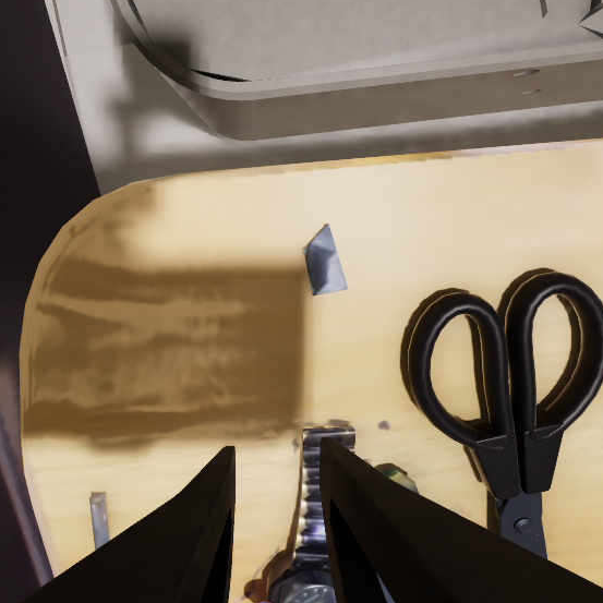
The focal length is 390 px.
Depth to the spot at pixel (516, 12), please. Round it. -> 15 cm.
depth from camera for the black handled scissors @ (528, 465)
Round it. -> 15 cm.
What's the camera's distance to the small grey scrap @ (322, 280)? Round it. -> 13 cm.
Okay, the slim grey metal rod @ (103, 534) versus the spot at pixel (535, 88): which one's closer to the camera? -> The slim grey metal rod @ (103, 534).
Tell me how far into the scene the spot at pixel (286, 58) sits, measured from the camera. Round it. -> 14 cm.
